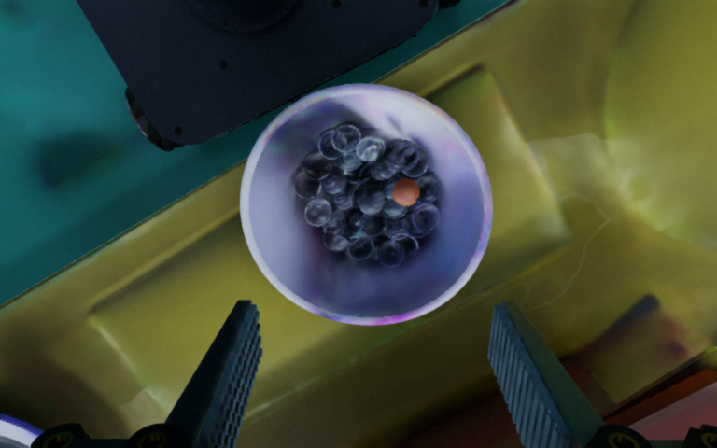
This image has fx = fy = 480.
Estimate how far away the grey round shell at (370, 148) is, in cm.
27.4
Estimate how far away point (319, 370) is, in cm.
32.1
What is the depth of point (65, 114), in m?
1.00
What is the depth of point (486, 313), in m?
0.31
